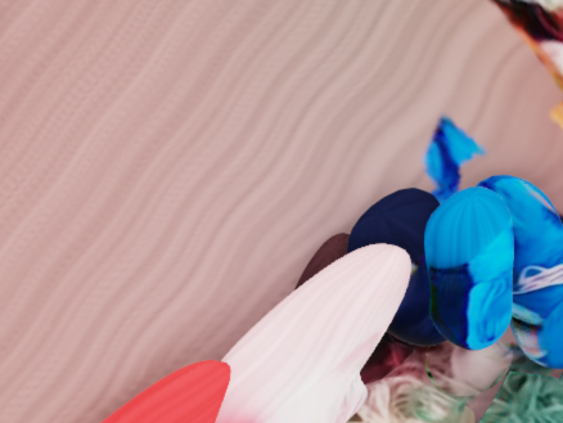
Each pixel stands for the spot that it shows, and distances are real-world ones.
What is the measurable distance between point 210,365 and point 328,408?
3.56 inches

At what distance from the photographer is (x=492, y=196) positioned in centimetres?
74.7

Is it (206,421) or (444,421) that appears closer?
(206,421)

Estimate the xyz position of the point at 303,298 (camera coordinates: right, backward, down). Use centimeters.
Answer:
(1.5, -73.2, 5.8)

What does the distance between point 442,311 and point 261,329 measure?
13.5 centimetres

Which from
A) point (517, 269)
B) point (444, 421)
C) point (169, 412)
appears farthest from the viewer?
point (444, 421)

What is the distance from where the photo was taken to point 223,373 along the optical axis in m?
0.728

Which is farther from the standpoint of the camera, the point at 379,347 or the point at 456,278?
the point at 379,347

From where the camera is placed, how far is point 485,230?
748 millimetres

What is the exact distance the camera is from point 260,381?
72.4 cm

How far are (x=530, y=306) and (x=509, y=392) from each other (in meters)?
0.096

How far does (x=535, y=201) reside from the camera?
2.522 ft

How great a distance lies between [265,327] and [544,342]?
221 millimetres

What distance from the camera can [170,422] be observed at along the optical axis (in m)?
0.724

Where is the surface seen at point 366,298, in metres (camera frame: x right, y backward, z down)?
(0.057, -0.731, 0.058)

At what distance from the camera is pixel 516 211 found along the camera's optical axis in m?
0.772

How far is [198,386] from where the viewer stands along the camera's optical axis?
72.6 centimetres

